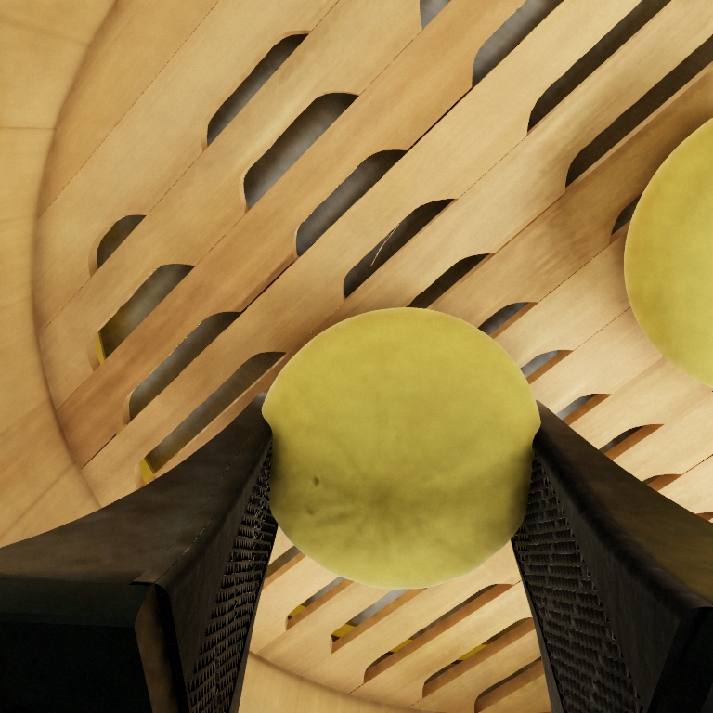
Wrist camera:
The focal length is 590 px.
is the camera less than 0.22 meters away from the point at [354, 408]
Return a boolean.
True
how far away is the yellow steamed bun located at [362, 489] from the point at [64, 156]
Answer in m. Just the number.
0.090
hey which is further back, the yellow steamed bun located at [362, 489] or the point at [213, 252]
point at [213, 252]
